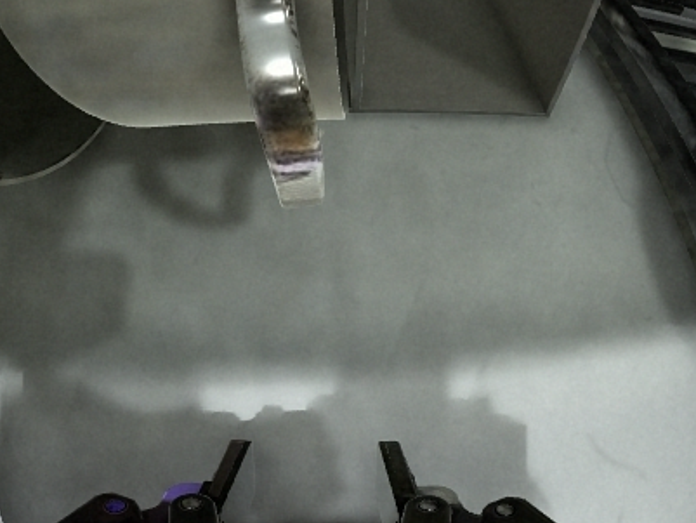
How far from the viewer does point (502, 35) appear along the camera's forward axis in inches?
12.02

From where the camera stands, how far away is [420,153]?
0.26 meters

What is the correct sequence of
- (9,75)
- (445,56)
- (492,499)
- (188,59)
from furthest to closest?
(445,56), (9,75), (492,499), (188,59)

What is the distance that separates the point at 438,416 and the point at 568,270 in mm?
102

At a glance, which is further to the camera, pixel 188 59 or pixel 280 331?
pixel 280 331

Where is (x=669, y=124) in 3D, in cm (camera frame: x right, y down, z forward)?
(21.2, -8.4, 25.1)

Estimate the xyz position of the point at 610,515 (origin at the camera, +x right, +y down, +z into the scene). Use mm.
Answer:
(119, 117, 171)

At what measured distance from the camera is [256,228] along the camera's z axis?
0.760 ft

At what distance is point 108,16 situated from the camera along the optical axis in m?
0.11

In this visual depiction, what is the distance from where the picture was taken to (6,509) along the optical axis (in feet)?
0.52

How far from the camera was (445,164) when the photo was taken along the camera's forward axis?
0.833 feet

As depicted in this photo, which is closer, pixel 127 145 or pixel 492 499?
pixel 492 499

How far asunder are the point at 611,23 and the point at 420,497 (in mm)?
344

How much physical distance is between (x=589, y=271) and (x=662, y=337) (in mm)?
55

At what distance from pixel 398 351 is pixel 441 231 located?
66mm

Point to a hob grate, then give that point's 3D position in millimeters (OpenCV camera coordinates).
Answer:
(632, 35), at (203, -153, 264)

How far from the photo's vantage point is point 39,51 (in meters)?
0.12

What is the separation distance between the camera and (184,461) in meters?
0.18
